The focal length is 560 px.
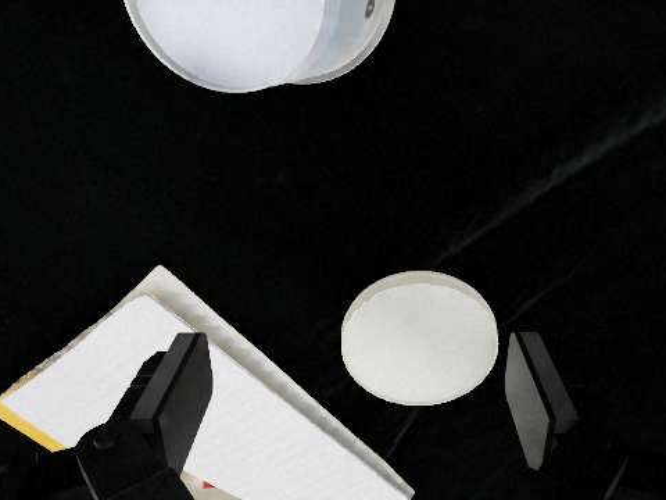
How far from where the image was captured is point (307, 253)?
269 mm

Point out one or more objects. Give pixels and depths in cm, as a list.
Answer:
- off-white disc (441, 321): 26.8 cm

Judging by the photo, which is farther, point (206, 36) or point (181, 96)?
point (181, 96)

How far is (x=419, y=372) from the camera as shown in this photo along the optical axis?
285 mm

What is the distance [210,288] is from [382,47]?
0.14 m

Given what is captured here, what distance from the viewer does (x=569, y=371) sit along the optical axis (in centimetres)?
14.0

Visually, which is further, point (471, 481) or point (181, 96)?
point (471, 481)

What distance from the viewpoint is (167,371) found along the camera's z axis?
141 millimetres

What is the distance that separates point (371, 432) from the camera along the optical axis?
1.071ft

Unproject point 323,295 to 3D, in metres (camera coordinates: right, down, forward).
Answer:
(-0.004, 0.022, 0.280)

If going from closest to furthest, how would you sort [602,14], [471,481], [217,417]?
[602,14], [217,417], [471,481]

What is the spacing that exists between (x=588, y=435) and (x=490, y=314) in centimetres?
15.6

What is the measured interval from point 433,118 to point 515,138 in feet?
0.12

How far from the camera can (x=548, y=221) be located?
0.815ft

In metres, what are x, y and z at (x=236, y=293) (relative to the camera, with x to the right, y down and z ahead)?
(-0.048, 0.022, 0.285)

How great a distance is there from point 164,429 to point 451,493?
0.887ft

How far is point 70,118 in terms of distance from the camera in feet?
0.81

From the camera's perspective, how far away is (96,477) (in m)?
0.11
